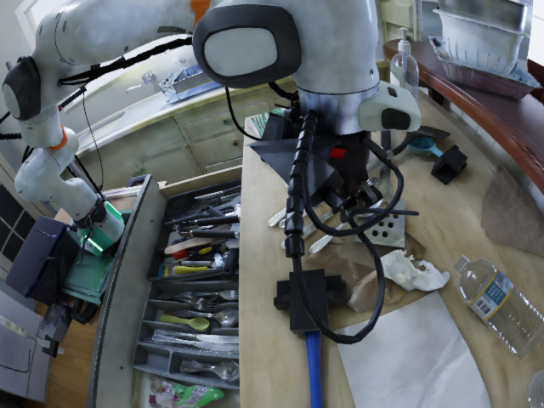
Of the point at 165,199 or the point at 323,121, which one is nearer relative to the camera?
the point at 323,121

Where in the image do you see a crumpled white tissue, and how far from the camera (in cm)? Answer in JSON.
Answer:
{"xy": [411, 278], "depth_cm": 31.4}

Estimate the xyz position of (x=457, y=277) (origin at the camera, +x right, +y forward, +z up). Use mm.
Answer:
(298, 303, -118)

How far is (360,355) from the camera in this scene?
0.27m

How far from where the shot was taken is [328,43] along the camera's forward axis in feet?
0.54

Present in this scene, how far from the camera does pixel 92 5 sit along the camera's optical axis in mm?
169

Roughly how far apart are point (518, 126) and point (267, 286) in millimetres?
551

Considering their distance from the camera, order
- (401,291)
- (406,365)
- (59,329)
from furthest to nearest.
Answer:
(59,329), (401,291), (406,365)

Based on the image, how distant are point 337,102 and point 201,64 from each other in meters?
0.13

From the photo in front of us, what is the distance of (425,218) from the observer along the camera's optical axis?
0.39 meters

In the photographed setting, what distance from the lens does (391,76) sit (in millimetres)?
512

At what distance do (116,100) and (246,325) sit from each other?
6.292ft

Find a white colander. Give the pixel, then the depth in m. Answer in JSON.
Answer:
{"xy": [466, 36], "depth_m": 0.330}

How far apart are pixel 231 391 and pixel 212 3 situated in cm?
69.2

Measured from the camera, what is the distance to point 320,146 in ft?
0.72

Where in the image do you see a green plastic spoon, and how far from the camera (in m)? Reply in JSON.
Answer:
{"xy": [202, 325], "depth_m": 0.527}

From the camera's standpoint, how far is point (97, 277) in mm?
623

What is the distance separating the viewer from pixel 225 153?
1.38 m

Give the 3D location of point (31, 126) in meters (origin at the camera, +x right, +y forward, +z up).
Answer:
(-0.521, 0.331, 0.169)

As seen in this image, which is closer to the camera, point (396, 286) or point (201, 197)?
point (396, 286)
